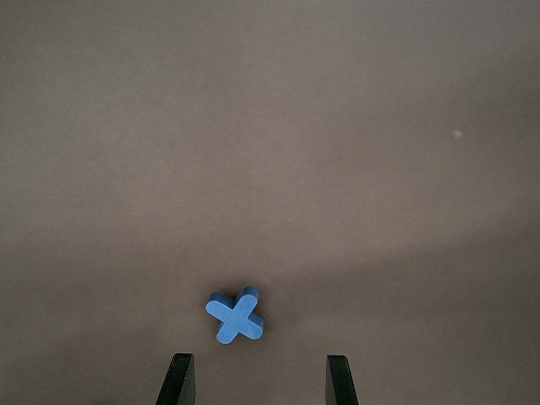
[INFO] depth reading for the surface at 468,389: 8.0in.
[INFO] the surface at 137,248 ↔ the surface at 134,20 distance: 3.9in.
[INFO] camera-to-surface at 134,20 distance: 6.1in.
[INFO] which farther the surface at 229,170 vs the surface at 310,400: The surface at 310,400.
[INFO] farther object (the surface at 496,374 | the surface at 175,89): The surface at 496,374.
[INFO] depth reading for the surface at 137,248: 7.2in.
[INFO] estimated 3D distance, the surface at 496,374 to the surface at 310,400: 3.8in.
